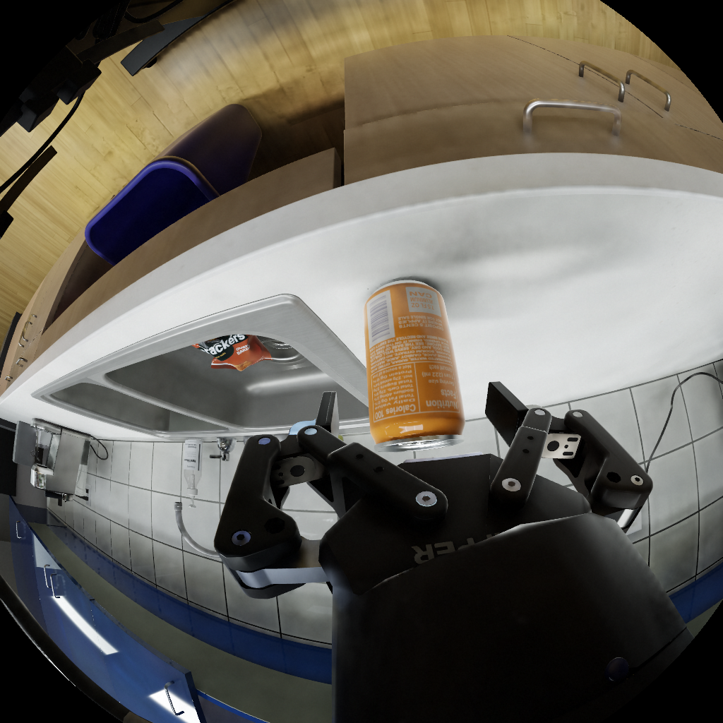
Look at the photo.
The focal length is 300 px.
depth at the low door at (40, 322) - 548 millimeters
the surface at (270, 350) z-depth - 628 millimeters
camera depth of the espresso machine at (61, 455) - 778 millimeters
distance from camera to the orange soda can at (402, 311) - 175 millimeters
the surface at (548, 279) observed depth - 186 millimeters
